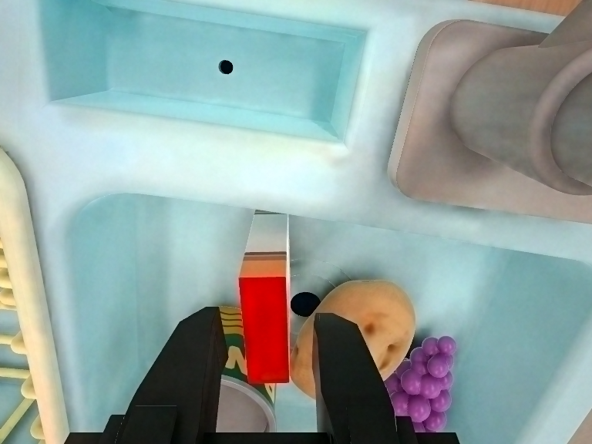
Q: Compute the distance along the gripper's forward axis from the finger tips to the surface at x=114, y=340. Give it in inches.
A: 1.4 inches
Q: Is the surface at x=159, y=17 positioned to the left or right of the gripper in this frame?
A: left
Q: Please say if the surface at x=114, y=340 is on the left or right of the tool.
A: left
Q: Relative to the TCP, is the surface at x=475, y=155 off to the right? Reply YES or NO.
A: YES
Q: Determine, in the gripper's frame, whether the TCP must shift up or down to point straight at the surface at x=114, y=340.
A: down
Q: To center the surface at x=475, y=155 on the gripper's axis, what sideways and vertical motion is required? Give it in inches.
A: 2.5 inches right, then 2.4 inches up
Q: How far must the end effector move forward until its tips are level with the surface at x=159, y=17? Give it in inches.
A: 2.5 inches
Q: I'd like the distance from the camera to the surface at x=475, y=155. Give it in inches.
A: 4.2 inches
